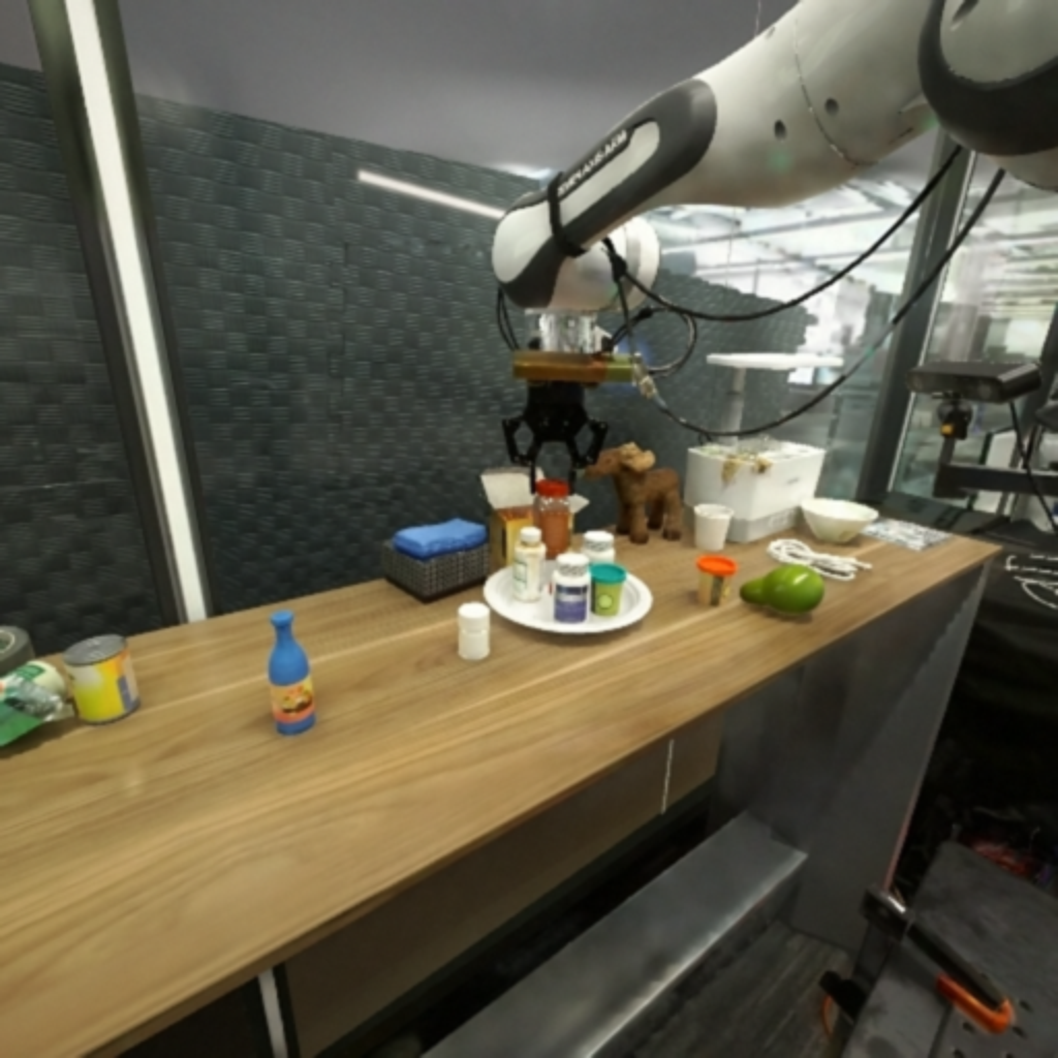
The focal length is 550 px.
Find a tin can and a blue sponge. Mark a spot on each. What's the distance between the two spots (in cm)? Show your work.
Tin can: at (94, 660), depth ≈ 46.8 cm
Blue sponge: at (459, 530), depth ≈ 76.1 cm
Offset in the image plane ≈ 29.5 cm
Depth offset = 76.1 - 46.8 = 29.3 cm
Straight-line distance = √(offset in the image plane² + depth offset²) = √(29.5² + 29.3²) = 41.6 cm
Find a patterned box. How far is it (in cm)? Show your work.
Location: (439, 579)
Opposite edges: (382, 567), (489, 571)
Size in pixels = √((489 - 382)² + (571 - 567)²) = 107 px
Physical size ≈ 14.9 cm
Depth = focal length · physical size / size in pixels = 550 · 14.9 / 107 = 76.6 cm
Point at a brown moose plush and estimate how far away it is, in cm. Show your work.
Location: (625, 474)
Opposite edges: (618, 509), (677, 473)
Size in pixels = √((677 - 618)² + (509 - 473)²) = 69 px
Physical size ≈ 11.8 cm
Depth = focal length · physical size / size in pixels = 550 · 11.8 / 69 = 94.1 cm
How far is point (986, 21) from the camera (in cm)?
21.7
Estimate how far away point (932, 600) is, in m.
1.033
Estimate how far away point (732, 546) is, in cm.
95.5
